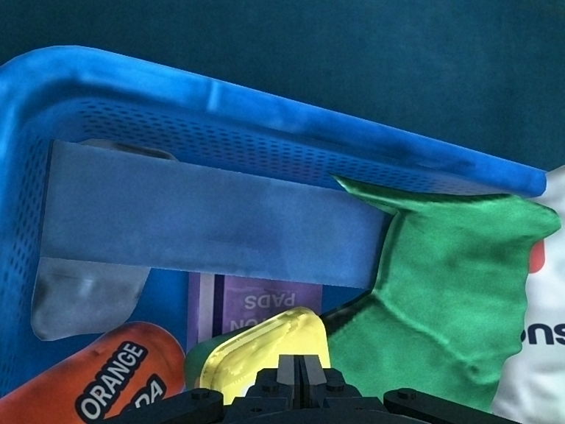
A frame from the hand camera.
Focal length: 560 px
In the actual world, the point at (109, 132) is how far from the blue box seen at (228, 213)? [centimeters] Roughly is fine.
8 centimeters
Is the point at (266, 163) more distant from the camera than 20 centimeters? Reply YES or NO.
YES
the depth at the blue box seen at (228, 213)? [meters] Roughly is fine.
0.28 meters
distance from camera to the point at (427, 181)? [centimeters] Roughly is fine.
33 centimeters
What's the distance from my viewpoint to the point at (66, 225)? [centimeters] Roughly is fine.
24 centimeters
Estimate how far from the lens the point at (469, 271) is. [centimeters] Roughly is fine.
32 centimeters
